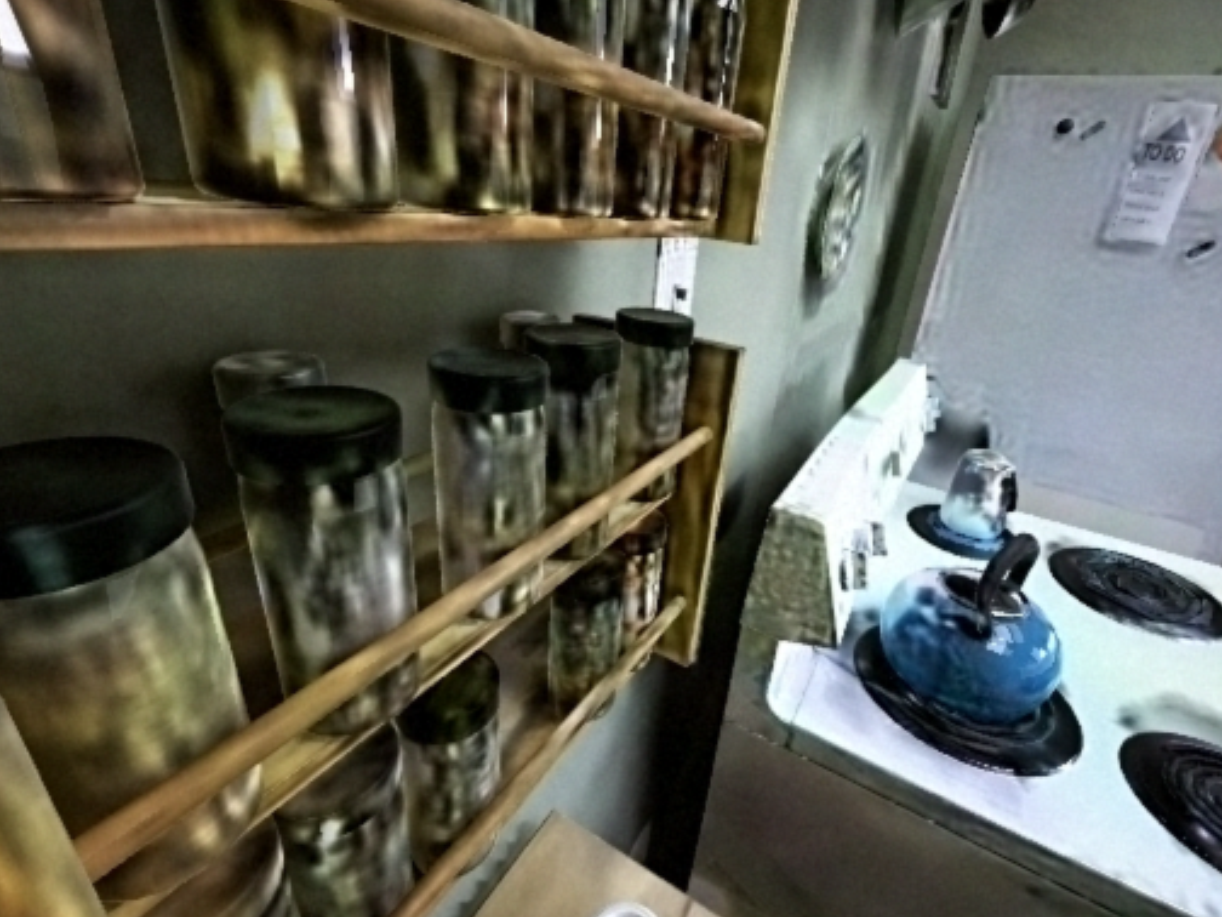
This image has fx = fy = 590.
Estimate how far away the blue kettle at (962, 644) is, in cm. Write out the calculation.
True size ≈ 17.9 cm
Edges: (894, 669), (1047, 615)
Size in pixels = √((1047 - 894)² + (669 - 615)²) = 162 px
Distance from the camera = focal length · true size / size in pixels = 590 · 17.9 / 162 = 65.2 cm
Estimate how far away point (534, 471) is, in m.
0.223
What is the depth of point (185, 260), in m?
0.183
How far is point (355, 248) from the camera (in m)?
0.231
